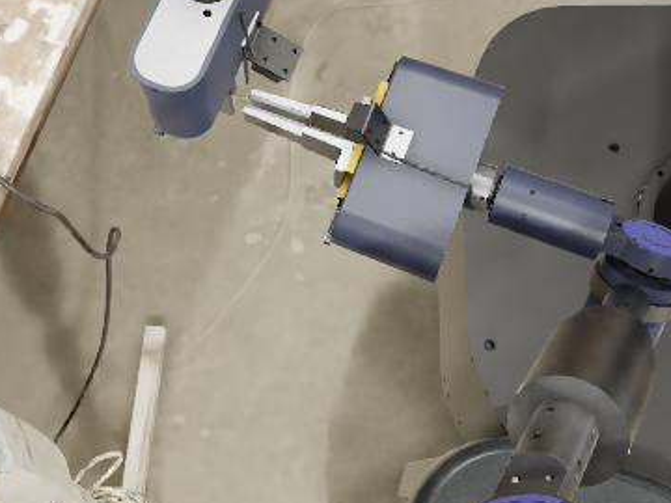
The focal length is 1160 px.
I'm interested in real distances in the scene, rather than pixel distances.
how far is it the spot at (x=567, y=144) to the spot at (x=170, y=144)
Answer in a sentence.
=> The Euclidean distance from the spot at (x=567, y=144) to the spot at (x=170, y=144) measures 0.69 meters.
Between the spot at (x=383, y=17) and the spot at (x=563, y=77), which is nearer the lens? Answer in a sentence.
=> When the spot at (x=563, y=77) and the spot at (x=383, y=17) are compared by distance to the camera, the closer is the spot at (x=563, y=77).
depth of the spot at (x=256, y=235)
Answer in a sentence.
=> From where the picture was taken, the spot at (x=256, y=235) is about 1.77 meters away.
how far away is the spot at (x=567, y=144) from the camera in this shot
Answer in a sentence.
=> From the lens, the spot at (x=567, y=144) is about 1.37 meters away.
What distance is the spot at (x=474, y=241) from the camera at? Answer in a sentence.
=> In this image, the depth of the spot at (x=474, y=241) is roughly 1.34 meters.
